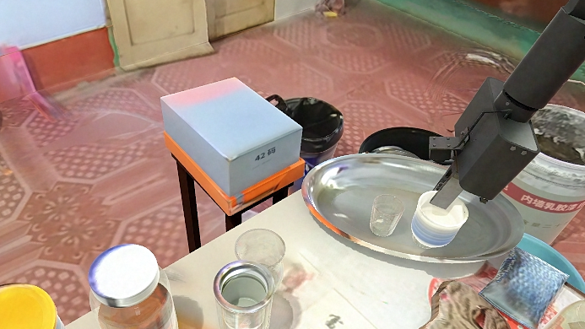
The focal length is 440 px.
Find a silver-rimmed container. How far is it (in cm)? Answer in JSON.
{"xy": [239, 288], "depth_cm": 59.4}
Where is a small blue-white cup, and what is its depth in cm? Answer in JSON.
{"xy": [431, 228], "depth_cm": 56.2}
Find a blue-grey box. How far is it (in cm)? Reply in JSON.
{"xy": [241, 164], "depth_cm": 72.9}
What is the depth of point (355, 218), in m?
0.749
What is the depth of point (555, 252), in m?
1.236
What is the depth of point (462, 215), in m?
0.576
